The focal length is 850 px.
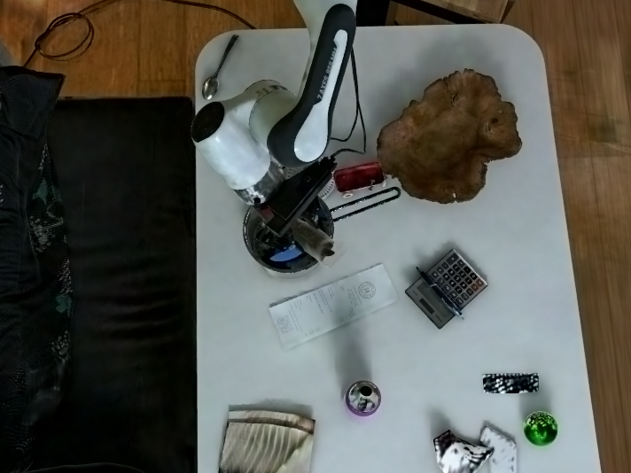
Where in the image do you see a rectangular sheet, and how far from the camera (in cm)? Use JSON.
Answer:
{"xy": [356, 304], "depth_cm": 168.5}

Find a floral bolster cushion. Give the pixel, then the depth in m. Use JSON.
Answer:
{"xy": [2, 190], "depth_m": 1.793}

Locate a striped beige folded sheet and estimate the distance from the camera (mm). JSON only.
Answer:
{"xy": [284, 435], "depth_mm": 1599}

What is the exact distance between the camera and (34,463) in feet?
5.937

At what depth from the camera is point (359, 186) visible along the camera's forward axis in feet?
5.661

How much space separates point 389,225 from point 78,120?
798mm

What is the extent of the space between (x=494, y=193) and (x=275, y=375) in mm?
583

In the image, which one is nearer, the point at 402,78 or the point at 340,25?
the point at 340,25

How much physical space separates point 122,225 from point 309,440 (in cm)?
68.3

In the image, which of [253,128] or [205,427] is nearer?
[253,128]

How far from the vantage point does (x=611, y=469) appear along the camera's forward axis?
231.3 cm

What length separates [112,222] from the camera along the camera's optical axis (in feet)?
6.393

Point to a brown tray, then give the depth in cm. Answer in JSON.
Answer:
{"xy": [457, 150], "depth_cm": 176.3}

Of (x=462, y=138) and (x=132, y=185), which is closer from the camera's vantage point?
(x=462, y=138)

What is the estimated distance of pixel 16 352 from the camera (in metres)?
1.729

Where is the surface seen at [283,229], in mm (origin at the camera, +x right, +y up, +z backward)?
(-52, 11, -1395)

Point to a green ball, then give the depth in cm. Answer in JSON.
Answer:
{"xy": [542, 422], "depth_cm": 156.9}

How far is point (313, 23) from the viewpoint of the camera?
1.274 metres

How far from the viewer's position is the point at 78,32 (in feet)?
8.711

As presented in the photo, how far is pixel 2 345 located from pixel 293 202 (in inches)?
27.97

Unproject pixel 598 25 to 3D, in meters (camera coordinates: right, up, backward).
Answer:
(0.908, 0.679, -2.679)

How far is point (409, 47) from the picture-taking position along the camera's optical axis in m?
1.838
